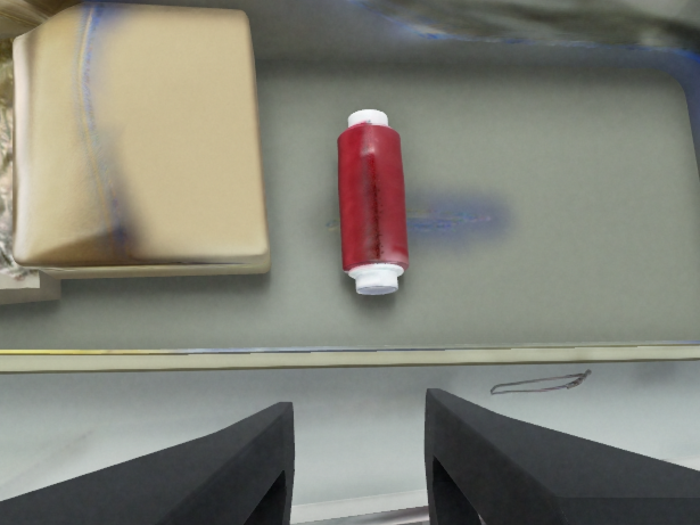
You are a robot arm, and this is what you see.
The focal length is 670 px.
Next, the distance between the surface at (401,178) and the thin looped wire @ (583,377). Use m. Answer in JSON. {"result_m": 0.088}
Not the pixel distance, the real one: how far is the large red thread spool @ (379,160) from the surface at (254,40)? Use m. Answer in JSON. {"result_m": 0.062}
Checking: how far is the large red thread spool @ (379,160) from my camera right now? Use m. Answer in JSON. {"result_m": 0.209}
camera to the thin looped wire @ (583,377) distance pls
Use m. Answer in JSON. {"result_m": 0.218}
